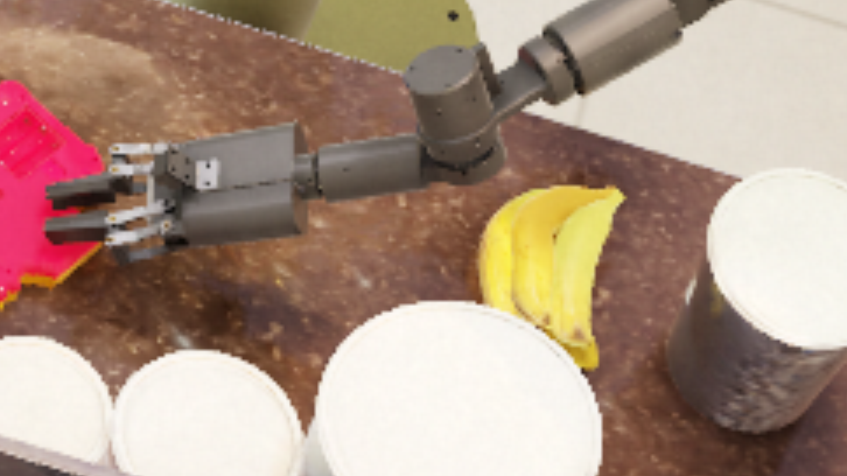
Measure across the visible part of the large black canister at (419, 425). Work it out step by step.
True size ≈ 22.3 cm
Endpoints: (318, 425), (602, 425)
Apparent size = 602 - 318 = 284 px
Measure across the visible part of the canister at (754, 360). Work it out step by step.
True size ≈ 13.2 cm
Endpoints: (676, 313), (814, 397)
Apparent size = √((814 - 676)² + (397 - 313)²) = 162 px
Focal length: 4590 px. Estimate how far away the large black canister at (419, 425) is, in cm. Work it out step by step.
Distance from the camera = focal length · true size / apparent size = 4590 · 22.3 / 284 = 360.4 cm
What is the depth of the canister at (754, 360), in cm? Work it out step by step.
Distance from the camera = focal length · true size / apparent size = 4590 · 13.2 / 162 = 374.0 cm
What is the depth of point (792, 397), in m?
3.741
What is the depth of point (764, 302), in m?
3.657
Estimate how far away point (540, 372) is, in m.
3.519
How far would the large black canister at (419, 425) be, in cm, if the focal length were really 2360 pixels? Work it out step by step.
Distance from the camera = focal length · true size / apparent size = 2360 · 22.3 / 284 = 185.3 cm
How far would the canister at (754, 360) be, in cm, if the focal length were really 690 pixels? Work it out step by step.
Distance from the camera = focal length · true size / apparent size = 690 · 13.2 / 162 = 56.2 cm
